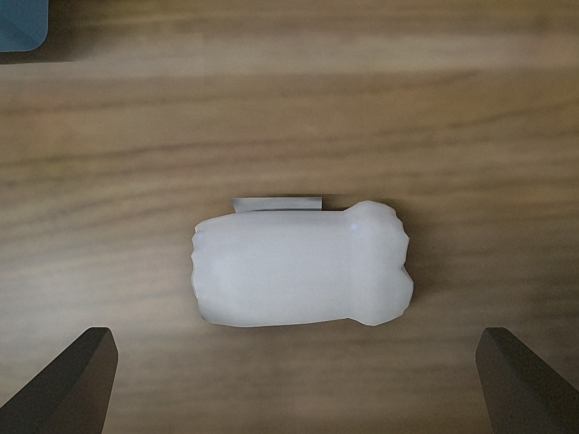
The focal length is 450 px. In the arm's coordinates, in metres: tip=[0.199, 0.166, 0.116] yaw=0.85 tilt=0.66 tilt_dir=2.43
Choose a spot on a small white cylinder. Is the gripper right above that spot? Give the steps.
Small white cylinder: pixel (356, 274)
Where the gripper would land: (296, 323)
Error right in the picture ≈ 0.014 m
Error up in the picture ≈ 0.014 m
Picture right, in the arm's axes = (cos(yaw), sin(yaw)) = (cos(0.85), sin(0.85)) = (0.660, 0.751)
Picture up, in the arm's axes = (-sin(yaw), cos(yaw)) = (-0.751, 0.660)
Move = error right · picture right + error up · picture up = 0.014 · (0.660, 0.751) + 0.014 · (-0.751, 0.660) = (-0.001, 0.020) m
Goal = tip + move = (0.199, 0.166) + (-0.001, 0.020) = (0.198, 0.186) m
Length of the move = √((-0.001)² + 0.020²) = 0.02002 m
Lined up (within 0.02 m)? 0.02002 ≥ 0.02, so no
